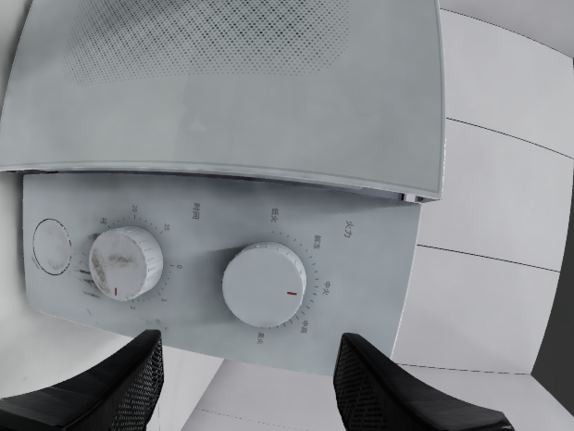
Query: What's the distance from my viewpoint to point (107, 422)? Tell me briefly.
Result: Depth: 59 mm.
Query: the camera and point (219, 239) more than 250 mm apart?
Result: no
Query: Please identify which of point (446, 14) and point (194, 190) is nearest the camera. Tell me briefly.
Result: Point (194, 190) is in front.
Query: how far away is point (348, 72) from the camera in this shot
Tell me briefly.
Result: Estimated at 132 mm.
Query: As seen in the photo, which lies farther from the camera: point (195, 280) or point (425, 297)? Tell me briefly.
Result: Point (425, 297).
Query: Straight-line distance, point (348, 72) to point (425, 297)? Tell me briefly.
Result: It comes to 1024 mm.
